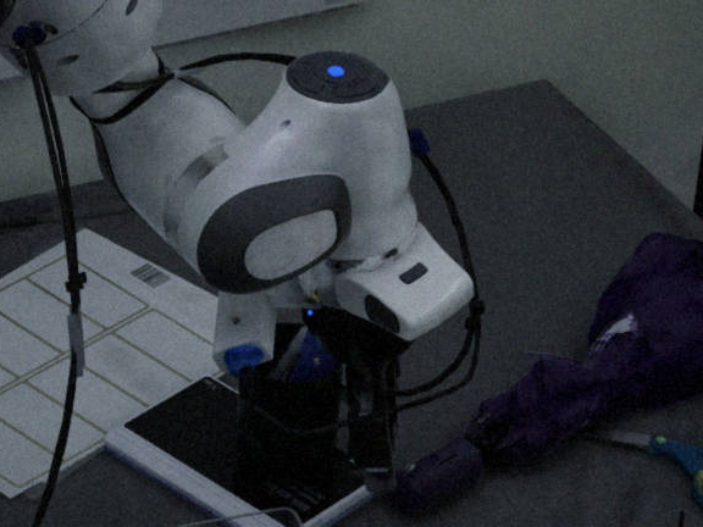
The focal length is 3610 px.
From the camera's viewpoint, the closer of point column 455, row 3 and point column 350, row 231 is point column 350, row 231.
The distance between the camera and point column 688, row 458 comes out to 2.93 m.
In this photo, of point column 571, row 131 and point column 66, row 510, the one closer to the camera is point column 66, row 510.
The camera is separated from the purple umbrella at column 688, row 300 by 3.00 m.
